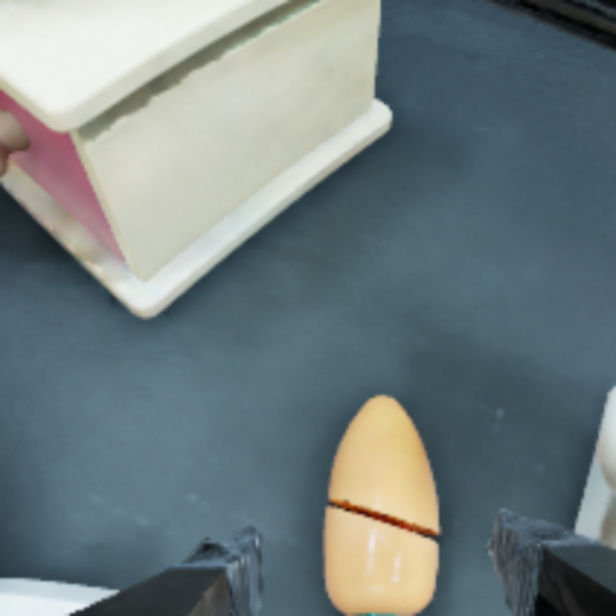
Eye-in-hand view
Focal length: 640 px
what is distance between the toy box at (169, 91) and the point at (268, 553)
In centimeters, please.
15 centimeters
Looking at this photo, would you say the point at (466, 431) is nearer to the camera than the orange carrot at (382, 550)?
No
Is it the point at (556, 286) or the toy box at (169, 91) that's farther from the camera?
The point at (556, 286)
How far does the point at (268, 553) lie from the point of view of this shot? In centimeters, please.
20 centimeters
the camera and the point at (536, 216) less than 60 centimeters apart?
Yes
